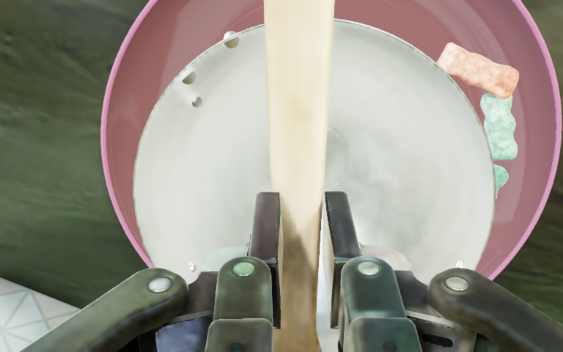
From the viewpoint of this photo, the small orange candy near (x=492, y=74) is 0.229 m away.
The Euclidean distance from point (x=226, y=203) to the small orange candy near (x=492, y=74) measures 0.120 m.
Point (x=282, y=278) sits 0.178 m from the camera.
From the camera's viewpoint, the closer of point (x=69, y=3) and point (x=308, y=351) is point (x=308, y=351).
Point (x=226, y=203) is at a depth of 0.247 m.
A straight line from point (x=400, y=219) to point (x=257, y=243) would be 0.112 m long.
